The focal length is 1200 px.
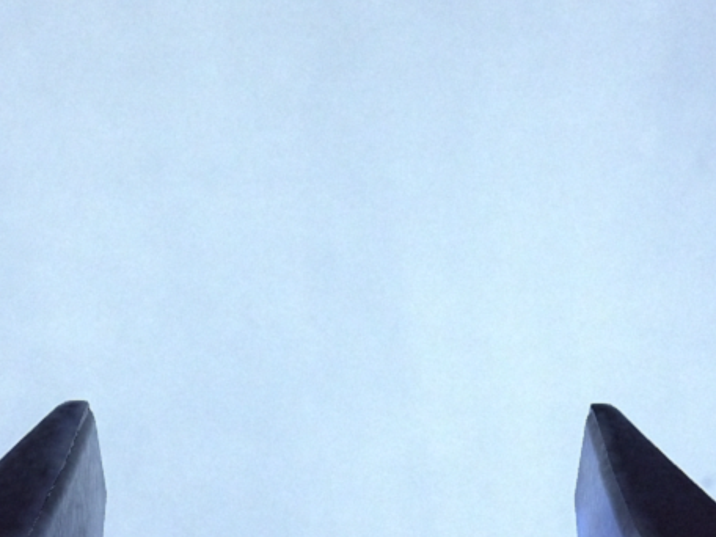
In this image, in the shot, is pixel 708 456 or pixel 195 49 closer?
pixel 195 49

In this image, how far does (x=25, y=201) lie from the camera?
0.538ft

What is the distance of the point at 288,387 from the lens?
0.576 feet

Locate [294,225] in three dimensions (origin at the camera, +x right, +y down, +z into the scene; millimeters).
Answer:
(-9, -6, 165)

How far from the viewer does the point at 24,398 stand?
17.7cm

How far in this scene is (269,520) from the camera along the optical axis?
0.18 m

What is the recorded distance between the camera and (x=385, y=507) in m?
0.18

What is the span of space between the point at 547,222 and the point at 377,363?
32 millimetres

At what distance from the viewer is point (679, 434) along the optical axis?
17.8cm

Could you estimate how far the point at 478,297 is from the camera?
0.17 meters

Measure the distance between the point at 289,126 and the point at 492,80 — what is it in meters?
0.03

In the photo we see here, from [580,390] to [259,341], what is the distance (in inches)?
1.85

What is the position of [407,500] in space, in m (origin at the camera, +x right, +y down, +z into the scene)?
(0.008, 0.035, 0.183)

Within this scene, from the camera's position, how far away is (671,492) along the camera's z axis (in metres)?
0.08

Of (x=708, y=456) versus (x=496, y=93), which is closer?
(x=496, y=93)

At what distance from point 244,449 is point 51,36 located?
0.07m

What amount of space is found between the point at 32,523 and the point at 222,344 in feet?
0.31

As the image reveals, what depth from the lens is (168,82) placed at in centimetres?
15.7

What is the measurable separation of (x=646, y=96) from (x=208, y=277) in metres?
0.06

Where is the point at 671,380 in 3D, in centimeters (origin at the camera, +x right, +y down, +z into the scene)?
(4.5, 1.6, 17.4)

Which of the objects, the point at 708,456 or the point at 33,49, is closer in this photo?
the point at 33,49
